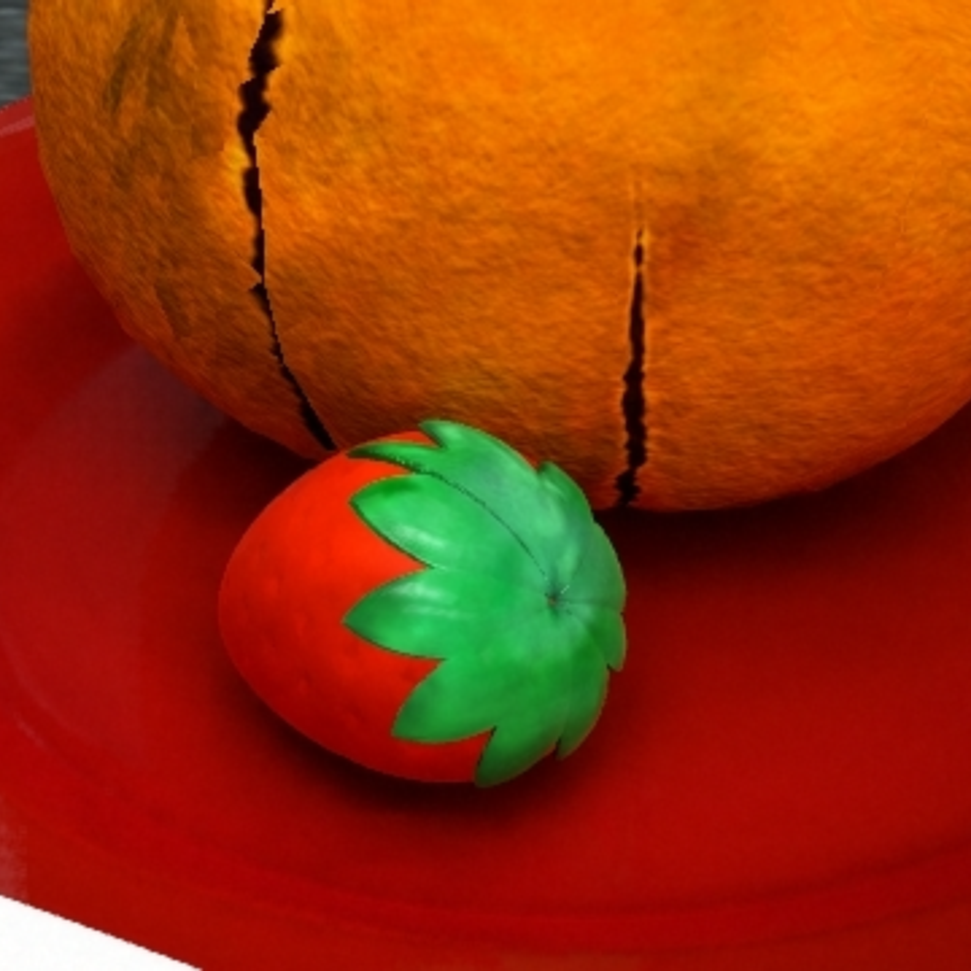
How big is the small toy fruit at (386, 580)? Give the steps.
Actual size: about 4.2 cm
Opposite edges: (256, 519), (606, 684)
Apparent size = sqrt((606 - 256)^2 + (684 - 519)^2) = 387 px
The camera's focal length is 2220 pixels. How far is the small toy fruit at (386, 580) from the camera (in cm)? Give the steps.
Distance = focal length * actual size / apparent size = 2220 * 4.2 / 387 = 24.1 cm
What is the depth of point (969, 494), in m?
0.29
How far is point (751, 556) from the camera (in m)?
0.28
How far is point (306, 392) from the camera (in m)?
0.26
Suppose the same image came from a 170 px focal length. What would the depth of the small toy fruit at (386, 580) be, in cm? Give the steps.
Distance = focal length * actual size / apparent size = 170 * 4.2 / 387 = 1.8 cm
